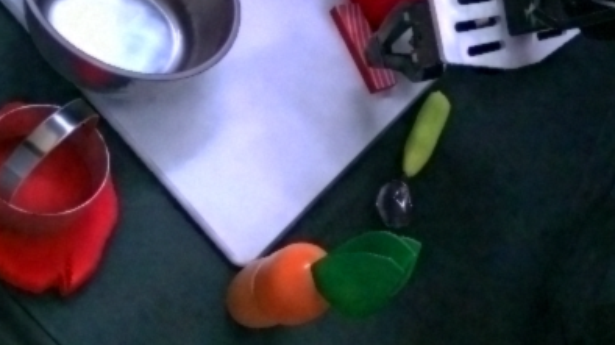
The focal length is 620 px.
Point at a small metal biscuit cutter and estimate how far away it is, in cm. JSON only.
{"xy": [55, 122], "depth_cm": 25.6}
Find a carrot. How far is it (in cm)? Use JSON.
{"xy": [361, 286], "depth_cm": 27.2}
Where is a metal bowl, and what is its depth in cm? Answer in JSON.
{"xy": [106, 5], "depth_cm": 38.3}
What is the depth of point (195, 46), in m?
0.40
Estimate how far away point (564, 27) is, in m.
0.28
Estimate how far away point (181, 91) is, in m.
0.39
